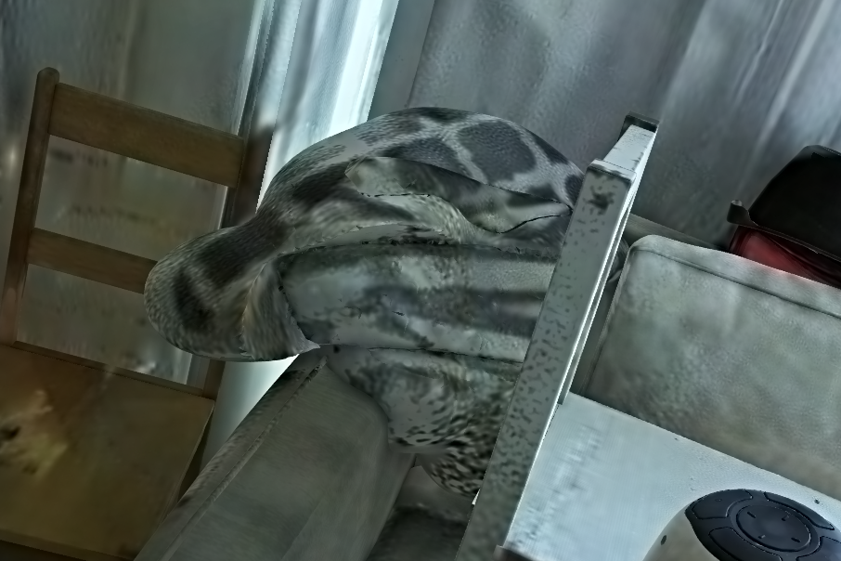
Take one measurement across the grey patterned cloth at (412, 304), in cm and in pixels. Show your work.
Physical size: about 9.8 cm
Opposite edges: (409, 349), (418, 243)
Apparent size = sqrt((418 - 409)^2 + (349 - 243)^2) = 106 px
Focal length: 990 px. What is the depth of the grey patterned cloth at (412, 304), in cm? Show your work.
Distance = focal length * physical size / apparent size = 990 * 9.8 / 106 = 91.5 cm
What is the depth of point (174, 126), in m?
1.140
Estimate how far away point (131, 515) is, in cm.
102.6
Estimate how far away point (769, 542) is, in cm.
41.1
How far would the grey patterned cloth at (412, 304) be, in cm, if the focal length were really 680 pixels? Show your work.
Distance = focal length * physical size / apparent size = 680 * 9.8 / 106 = 62.9 cm
